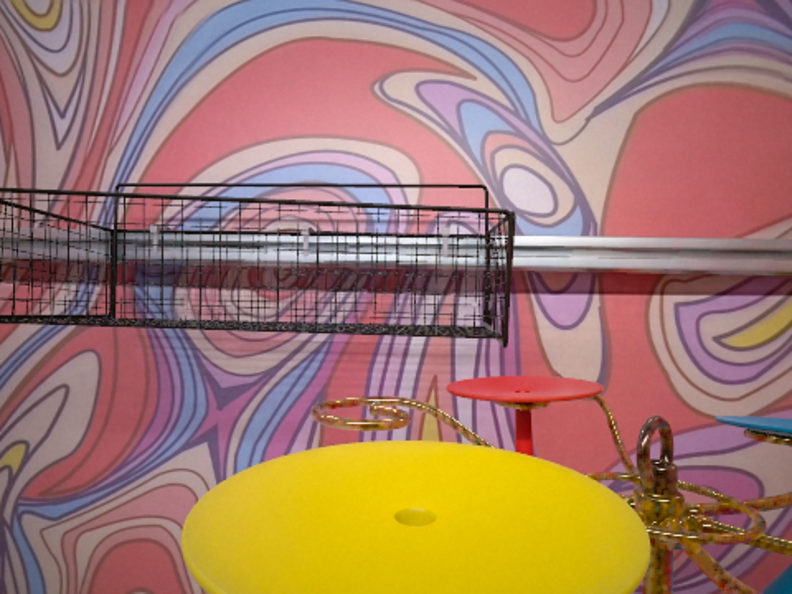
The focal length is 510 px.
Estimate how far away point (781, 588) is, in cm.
21.4
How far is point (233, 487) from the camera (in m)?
0.094
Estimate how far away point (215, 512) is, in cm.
8.3
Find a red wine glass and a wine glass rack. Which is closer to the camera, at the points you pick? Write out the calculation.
Red wine glass: at (499, 385), depth ≈ 26.5 cm
Wine glass rack: at (685, 518), depth ≈ 15.6 cm
Depths: 15.6 < 26.5
Answer: wine glass rack
